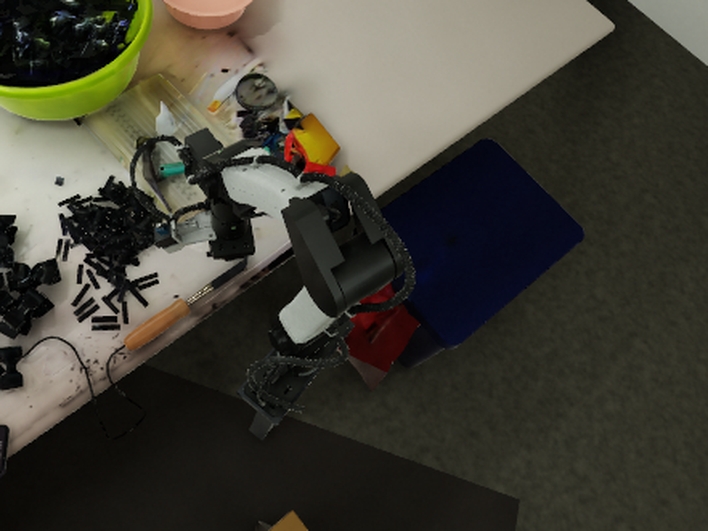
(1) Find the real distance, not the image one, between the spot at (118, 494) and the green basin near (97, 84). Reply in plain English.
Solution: Going straight from the spot at (118, 494) to the green basin near (97, 84) covers 101 cm.
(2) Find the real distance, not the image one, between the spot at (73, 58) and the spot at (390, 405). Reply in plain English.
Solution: Going straight from the spot at (73, 58) to the spot at (390, 405) covers 117 cm.
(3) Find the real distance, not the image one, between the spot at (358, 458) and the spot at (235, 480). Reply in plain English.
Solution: Going straight from the spot at (358, 458) to the spot at (235, 480) covers 32 cm.
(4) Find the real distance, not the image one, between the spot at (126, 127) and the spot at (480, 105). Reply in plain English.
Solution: Going straight from the spot at (126, 127) to the spot at (480, 105) covers 71 cm.
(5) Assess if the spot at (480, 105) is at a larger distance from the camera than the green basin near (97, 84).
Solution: Yes
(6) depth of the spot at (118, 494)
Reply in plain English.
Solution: In camera coordinates, the spot at (118, 494) has a depth of 152 cm.
